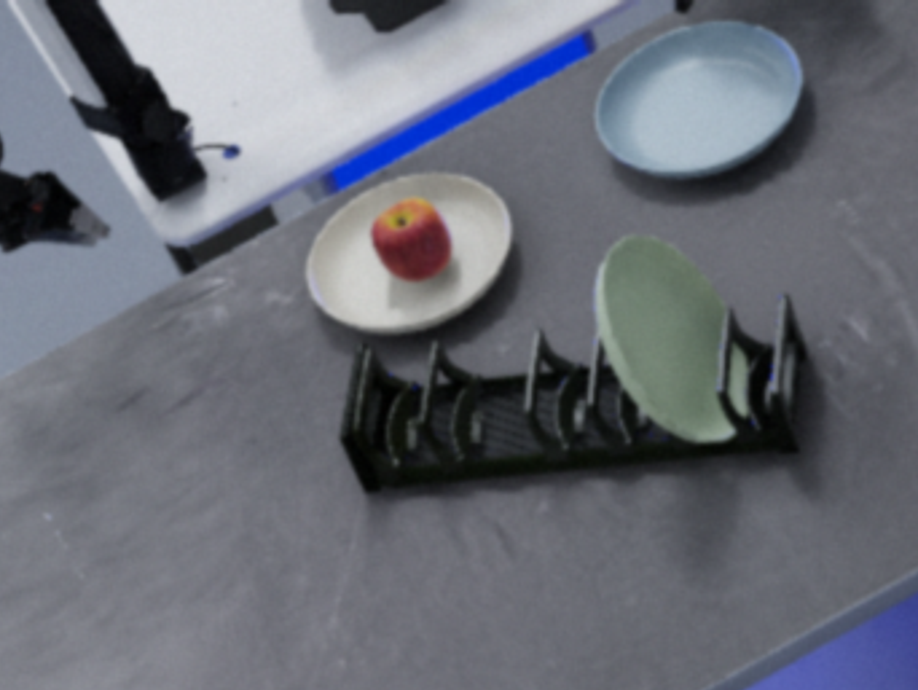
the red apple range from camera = 3.99 m.
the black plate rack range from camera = 3.88 m.
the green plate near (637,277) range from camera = 3.79 m.
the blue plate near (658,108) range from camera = 4.09 m.
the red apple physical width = 0.07 m.
